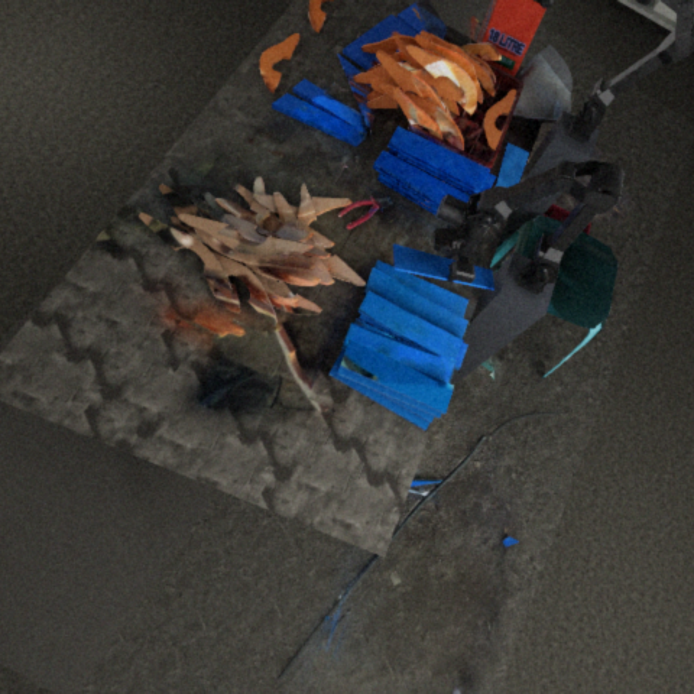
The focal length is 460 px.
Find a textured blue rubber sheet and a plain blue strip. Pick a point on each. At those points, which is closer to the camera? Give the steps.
Textured blue rubber sheet: at (474, 174), depth ≈ 133.4 cm
Plain blue strip: at (425, 365), depth ≈ 120.3 cm
Compare the depths: 120.3 < 133.4
Closer: plain blue strip
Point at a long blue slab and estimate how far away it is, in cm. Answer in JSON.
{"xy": [433, 269], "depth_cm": 124.6}
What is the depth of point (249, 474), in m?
1.052
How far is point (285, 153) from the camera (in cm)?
136.2
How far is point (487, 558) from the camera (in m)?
1.762
